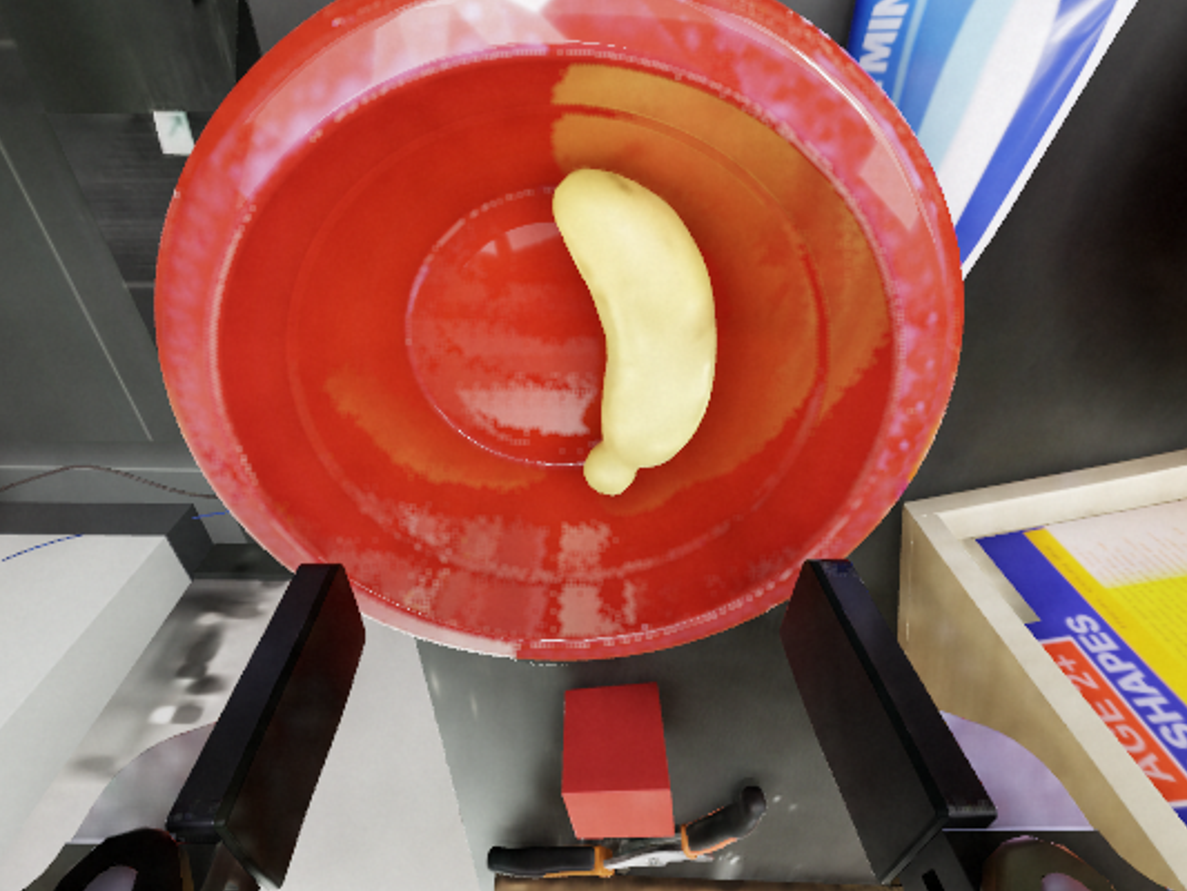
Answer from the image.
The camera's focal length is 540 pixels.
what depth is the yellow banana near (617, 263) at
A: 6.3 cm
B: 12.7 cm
B

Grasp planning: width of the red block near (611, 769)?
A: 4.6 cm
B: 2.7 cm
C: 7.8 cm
A

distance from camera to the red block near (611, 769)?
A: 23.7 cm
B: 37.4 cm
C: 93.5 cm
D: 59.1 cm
A

